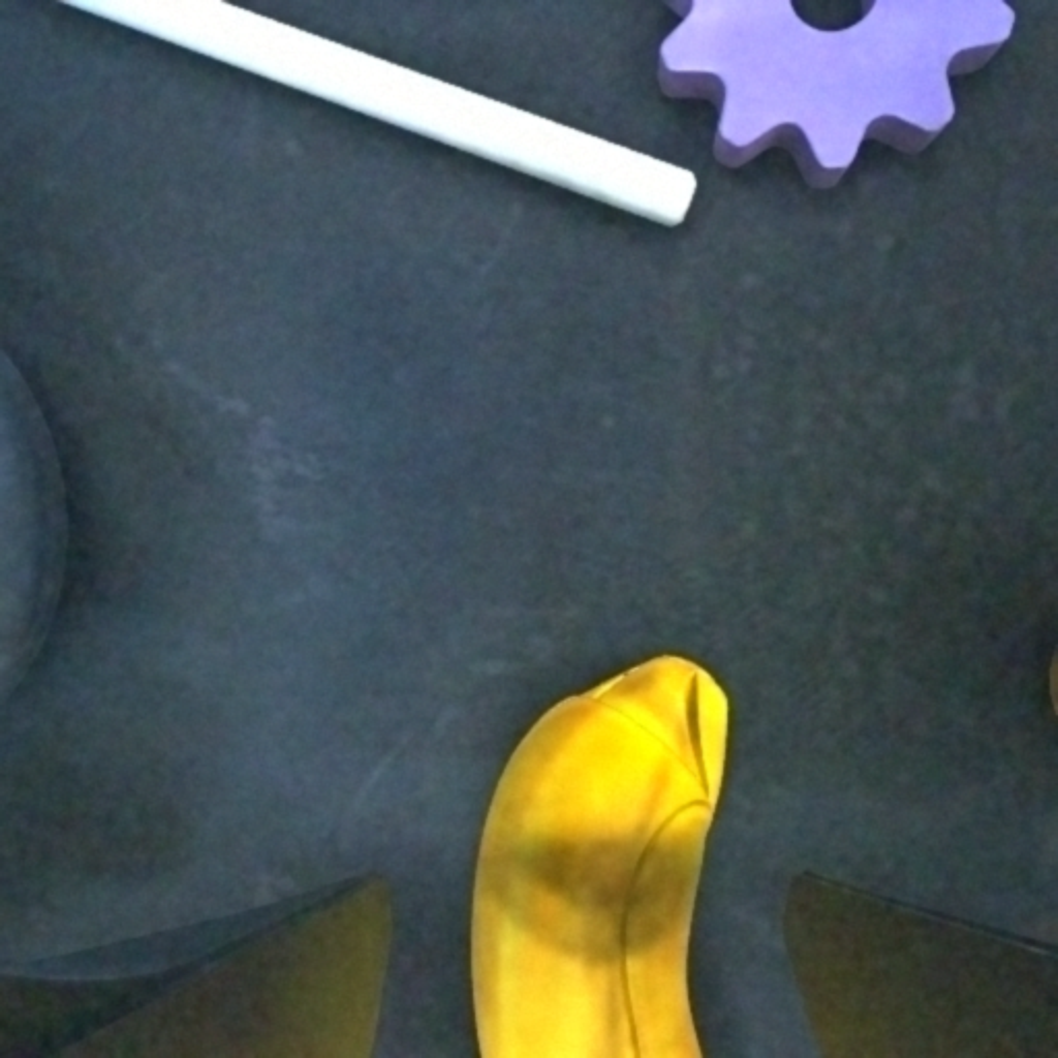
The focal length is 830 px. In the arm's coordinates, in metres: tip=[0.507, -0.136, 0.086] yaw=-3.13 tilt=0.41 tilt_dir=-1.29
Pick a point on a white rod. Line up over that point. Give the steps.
White rod: pixel (496, 127)
Going straight down, the gripper lands at: (595, 814)
Error right in the image ≈ -0.017 m
Error up in the image ≈ 0.114 m
Image right, in the arm's axes = (cos(yaw), sin(yaw)) = (cos(-3.13), sin(-3.13)) = (-1.000, -0.012)
Image up, in the arm's axes = (-sin(yaw), cos(yaw)) = (0.012, -1.000)
Move = error right × image right + error up × image up = -0.017 × (-1.000, -0.012) + 0.114 × (0.012, -1.000) = (0.018, -0.114) m
Target = tip + move = (0.507, -0.136) + (0.018, -0.114) = (0.525, -0.250) m
Length of the move = √(0.018² + (-0.114)²) = 0.115 m
Lined up already (within 0.02 m)? 0.115 ≥ 0.02, so no
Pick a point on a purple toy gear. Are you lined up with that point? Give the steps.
Purple toy gear: pixel (924, 40)
Going straight down, the gripper lands at: (595, 814)
Error right in the image ≈ 0.048 m
Error up in the image ≈ 0.123 m
Image right, in the arm's axes = (cos(yaw), sin(yaw)) = (cos(-3.13), sin(-3.13)) = (-1.000, -0.012)
Image up, in the arm's axes = (-sin(yaw), cos(yaw)) = (0.012, -1.000)
Move = error right × image right + error up × image up = 0.048 × (-1.000, -0.012) + 0.123 × (0.012, -1.000) = (-0.047, -0.124) m
Target = tip + move = (0.507, -0.136) + (-0.047, -0.124) = (0.460, -0.260) m
Length of the move = √((-0.047)² + (-0.124)²) = 0.133 m
Lined up (within 0.02 m)? 0.133 ≥ 0.02, so no
